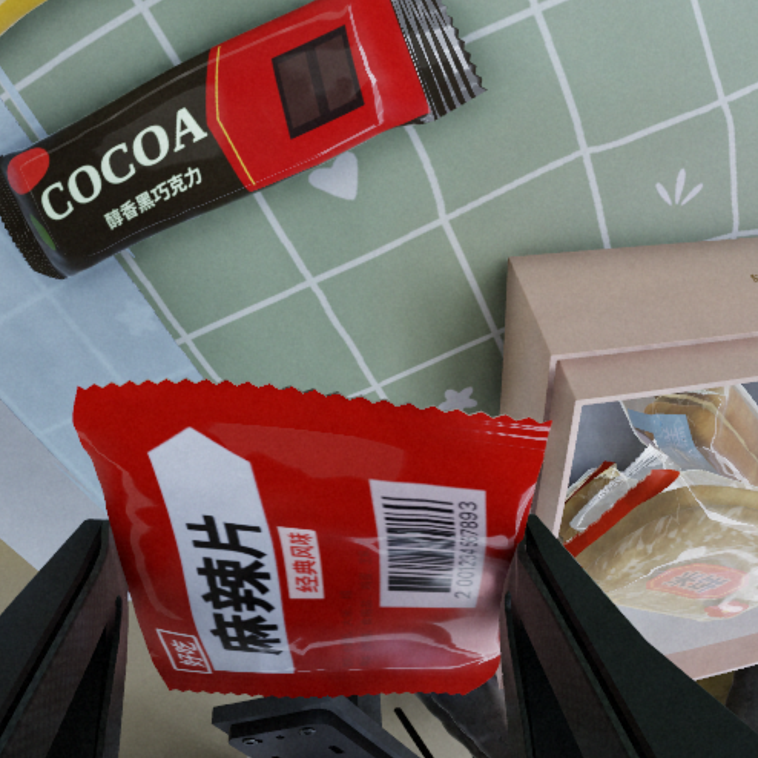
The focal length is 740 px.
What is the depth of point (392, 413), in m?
0.087
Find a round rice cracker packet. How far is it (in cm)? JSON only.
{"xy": [746, 536], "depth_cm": 19.2}
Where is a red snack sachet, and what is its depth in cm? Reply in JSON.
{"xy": [303, 511], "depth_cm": 9.4}
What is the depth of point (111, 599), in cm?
9.7
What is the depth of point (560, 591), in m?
0.086
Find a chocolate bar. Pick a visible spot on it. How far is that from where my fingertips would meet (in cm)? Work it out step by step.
Where the fingertips would meet: pixel (316, 559), depth ≈ 11.1 cm
Chocolate bar: pixel (378, 82), depth ≈ 18.1 cm
Ahead = object depth - fingertip depth = 18.1 - 11.1 = 7.0 cm
Right of the fingertips ≈ 1.5 cm
Down from the fingertips ≈ -9.8 cm
Total distance = sqrt(ahead^2 + right^2 + down^2) = sqrt(7.0^2 + 1.5^2 + (-9.8)^2) = 12.1 cm
